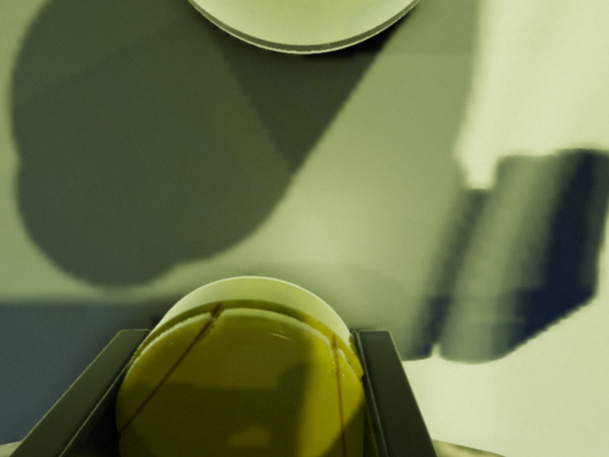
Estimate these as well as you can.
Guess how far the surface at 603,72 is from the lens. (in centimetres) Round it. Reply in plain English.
In camera coordinates, the surface at 603,72 has a depth of 7 centimetres.
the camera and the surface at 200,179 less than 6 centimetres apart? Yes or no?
no
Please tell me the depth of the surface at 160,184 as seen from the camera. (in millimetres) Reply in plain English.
From the viewpoint of this photo, the surface at 160,184 is 77 millimetres away.
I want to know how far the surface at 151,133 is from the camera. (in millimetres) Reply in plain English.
The surface at 151,133 lies at roughly 74 millimetres from the camera.
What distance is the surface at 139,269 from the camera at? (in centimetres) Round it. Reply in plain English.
The surface at 139,269 lies at roughly 8 centimetres from the camera.
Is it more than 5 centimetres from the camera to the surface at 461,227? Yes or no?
yes
